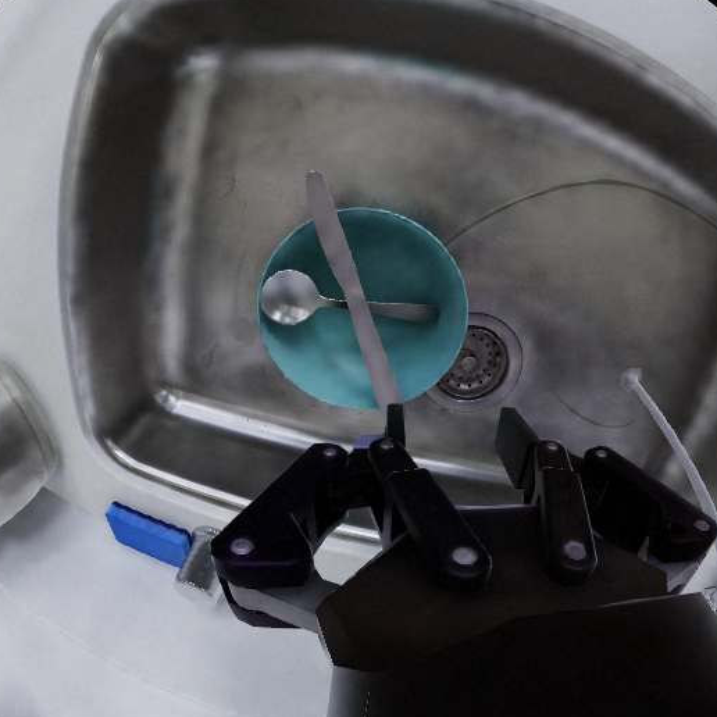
Prompt: Can you estimate how far the blue sponge near x=153, y=538 is from the utensil near x=382, y=384, in mm? Don't use digits.
Response: Two hundred seventy-eight millimetres.

Prompt: Can you estimate how far pixel x=295, y=371 is from pixel x=550, y=182, in mm? Don't use digits.
Response: Two hundred ninety-five millimetres.

Prompt: Can you estimate how far pixel x=550, y=28 is from pixel x=371, y=464, in mm? Don't use digits.
Response: Two hundred sixty-five millimetres.

